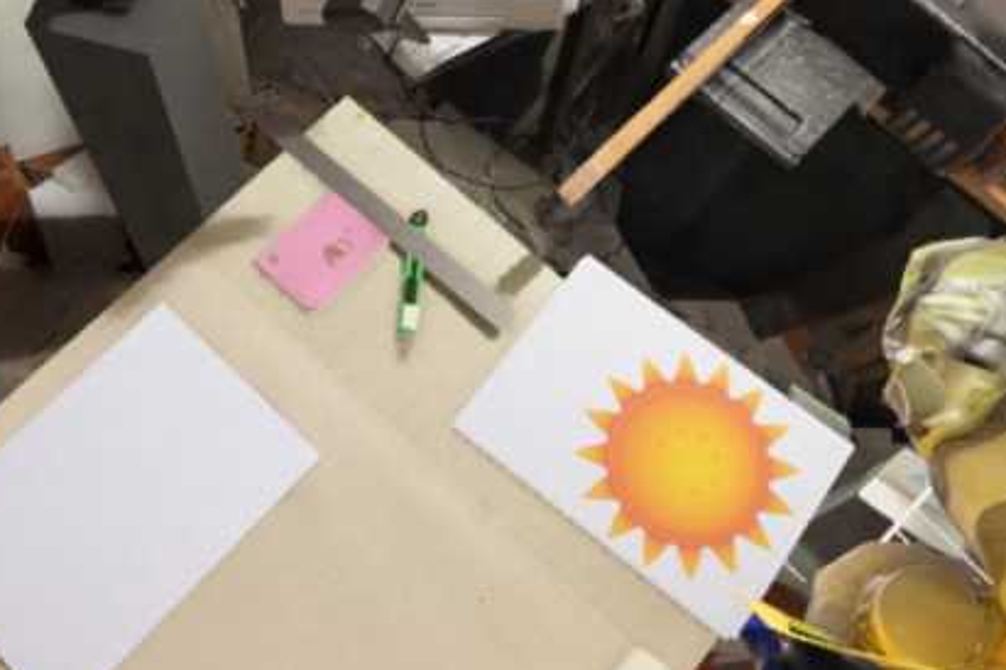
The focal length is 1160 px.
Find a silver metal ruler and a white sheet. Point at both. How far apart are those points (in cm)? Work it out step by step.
Silver metal ruler: at (483, 304), depth ≈ 112.1 cm
White sheet: at (62, 519), depth ≈ 103.0 cm
Offset in the image plane ≈ 41.8 cm
Depth offset = 112.1 − 103.0 = 9.1 cm
Total distance = √(offset in the image plane² + depth offset²) = √(41.8² + 9.1²) = 42.8 cm
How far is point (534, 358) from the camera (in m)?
1.110
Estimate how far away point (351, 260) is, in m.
1.144
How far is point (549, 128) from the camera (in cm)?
205.3
